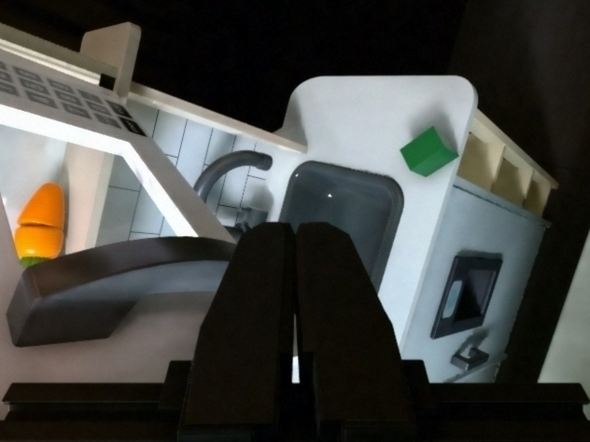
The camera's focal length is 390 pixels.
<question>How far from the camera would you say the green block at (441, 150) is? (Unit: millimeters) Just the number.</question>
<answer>361</answer>
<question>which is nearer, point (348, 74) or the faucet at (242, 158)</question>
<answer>faucet at (242, 158)</answer>
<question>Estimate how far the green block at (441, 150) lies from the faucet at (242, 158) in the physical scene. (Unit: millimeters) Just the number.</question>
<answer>219</answer>
